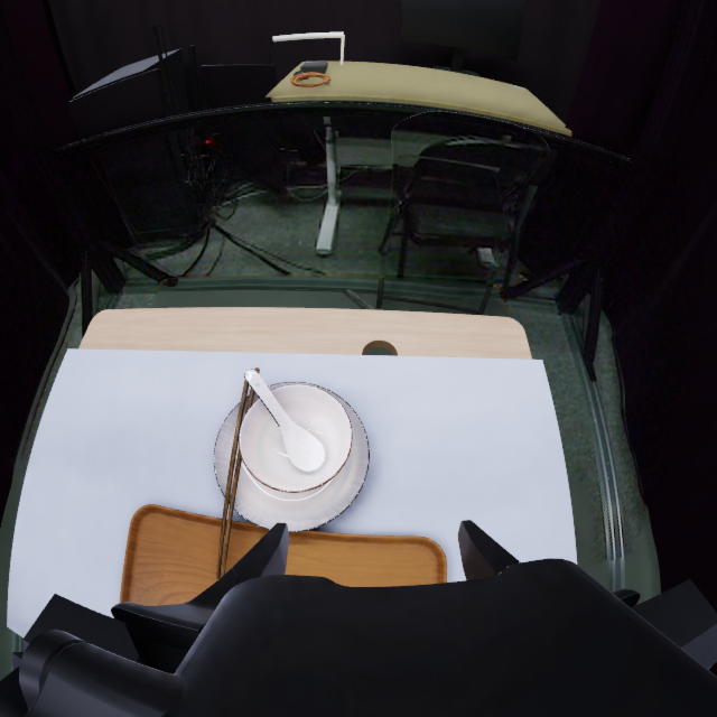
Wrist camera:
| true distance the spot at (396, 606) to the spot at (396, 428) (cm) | 40.8 |
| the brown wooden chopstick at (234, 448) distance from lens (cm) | 37.2 |
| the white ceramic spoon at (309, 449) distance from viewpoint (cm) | 39.2 |
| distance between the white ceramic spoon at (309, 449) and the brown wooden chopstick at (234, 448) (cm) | 8.6 |
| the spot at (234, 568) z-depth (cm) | 9.9 |
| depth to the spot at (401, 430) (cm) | 42.6 |
